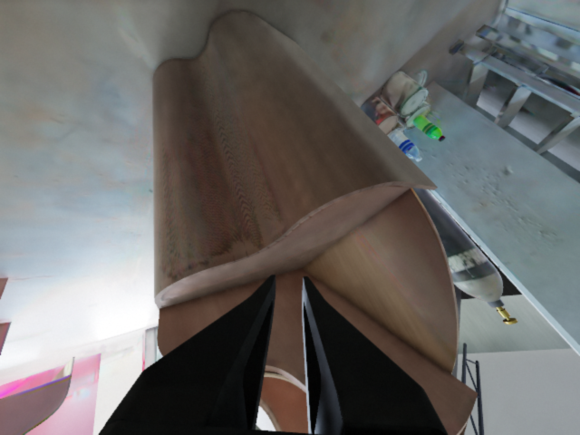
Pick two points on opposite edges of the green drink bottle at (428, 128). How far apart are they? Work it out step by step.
Actual size ≈ 19.5 cm
Edges: (415, 117), (439, 136)
Apparent size = √((439 − 415)² + (136 − 117)²) = 31 px
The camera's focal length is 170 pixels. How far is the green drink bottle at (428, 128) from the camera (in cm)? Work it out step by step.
Distance from the camera = focal length × actual size ÷ apparent size = 170 × 19.5 ÷ 31 = 106.9 cm
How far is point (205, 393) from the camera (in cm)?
3.4
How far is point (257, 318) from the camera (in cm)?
6.3
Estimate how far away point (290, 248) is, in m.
0.35
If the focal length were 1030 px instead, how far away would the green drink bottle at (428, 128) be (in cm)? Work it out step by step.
Distance from the camera = focal length × actual size ÷ apparent size = 1030 × 19.5 ÷ 31 = 647.9 cm
